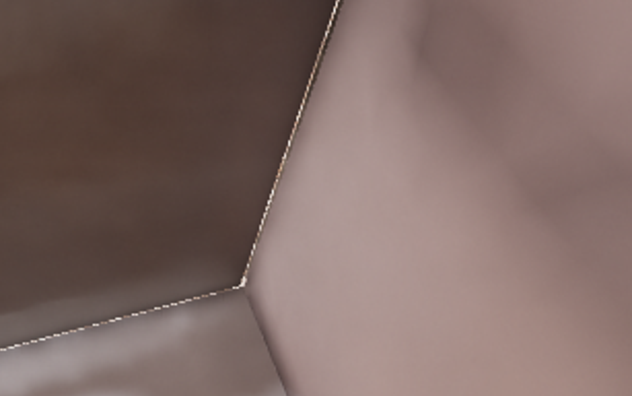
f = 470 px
hey which is further back, the surface at [433, 300] or the surface at [229, 135] Farther: the surface at [229, 135]
Give me the difference in range between the surface at [71, 73] and the surface at [569, 199], the first being farther. Answer in cm. Around 5.3 cm, I think.
Say the depth of the surface at [85, 174]. Answer in cm. Somewhere near 23.5 cm.
What is the depth value of the surface at [126, 304]? Answer in cm. It's about 35.7 cm away.
Give me the range from the camera to the surface at [66, 229]. Answer in cm. Roughly 26.1 cm.
